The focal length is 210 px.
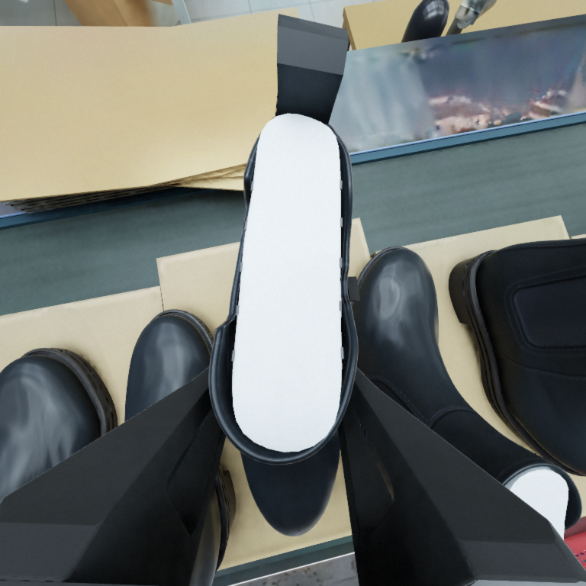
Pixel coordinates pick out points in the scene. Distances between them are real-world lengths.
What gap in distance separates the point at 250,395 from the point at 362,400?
38 mm

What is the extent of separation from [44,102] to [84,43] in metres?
0.119

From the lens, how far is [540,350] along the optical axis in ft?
0.598

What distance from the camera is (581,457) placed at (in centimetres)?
19.3

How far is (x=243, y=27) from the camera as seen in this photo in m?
0.344

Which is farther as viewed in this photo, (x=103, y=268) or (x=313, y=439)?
(x=103, y=268)

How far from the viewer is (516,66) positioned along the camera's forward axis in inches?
17.03

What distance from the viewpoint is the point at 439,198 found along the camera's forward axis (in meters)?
0.407

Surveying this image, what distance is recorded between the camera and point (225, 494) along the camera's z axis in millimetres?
202

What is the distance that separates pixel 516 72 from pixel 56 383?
0.911 metres

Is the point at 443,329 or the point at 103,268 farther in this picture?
the point at 103,268

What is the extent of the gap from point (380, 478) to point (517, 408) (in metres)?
0.241

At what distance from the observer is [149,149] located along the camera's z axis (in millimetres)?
314

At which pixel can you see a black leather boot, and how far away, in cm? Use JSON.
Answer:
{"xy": [283, 352], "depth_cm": 5.6}

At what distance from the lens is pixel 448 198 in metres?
0.407

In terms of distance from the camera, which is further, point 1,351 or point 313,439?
point 1,351

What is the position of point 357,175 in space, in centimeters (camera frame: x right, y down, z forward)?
(12.7, -23.2, 40.9)

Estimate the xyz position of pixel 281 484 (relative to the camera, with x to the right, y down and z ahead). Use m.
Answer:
(-0.009, 0.138, 0.150)
